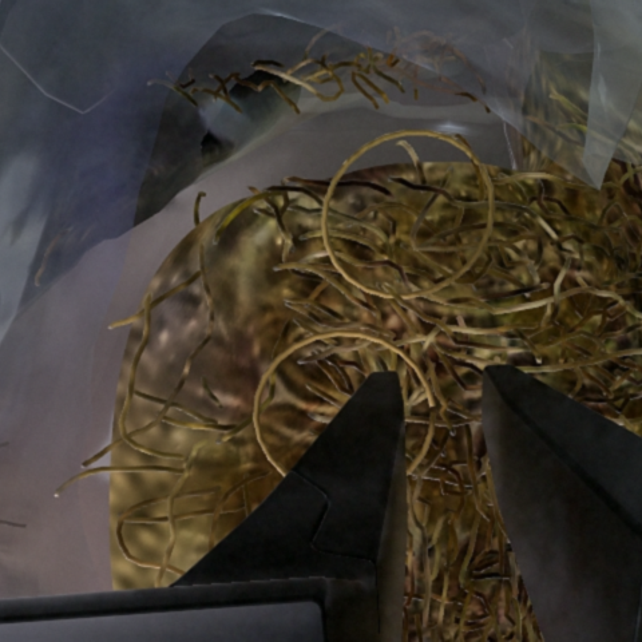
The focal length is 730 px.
| gripper advance to level with point x=372, y=288 (centimeters) | 2 |
| forward gap from the fingertips along the approach axis to point x=566, y=276 (centimeters) | 3 |
| point x=352, y=252 left or right of hand | left |
| point x=352, y=252 distance along gripper axis (centimeters) | 3 |
| fingertip-to-point x=566, y=276 lateral offset (centimeters) | right by 3 |
